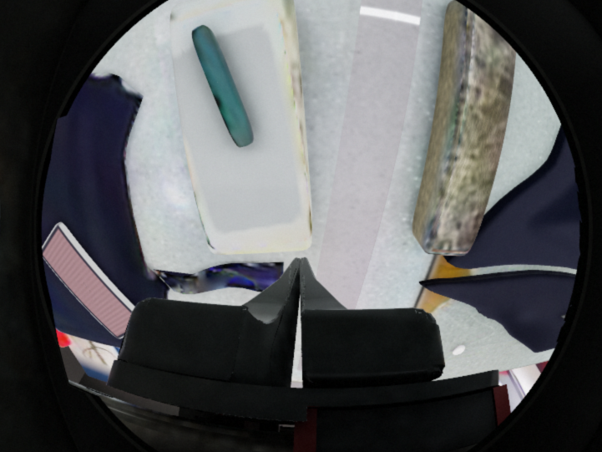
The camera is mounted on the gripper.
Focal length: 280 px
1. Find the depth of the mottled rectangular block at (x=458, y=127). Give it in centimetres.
16.9 cm
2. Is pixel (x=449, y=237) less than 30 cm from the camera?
yes
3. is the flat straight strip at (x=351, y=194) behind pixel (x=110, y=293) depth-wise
no
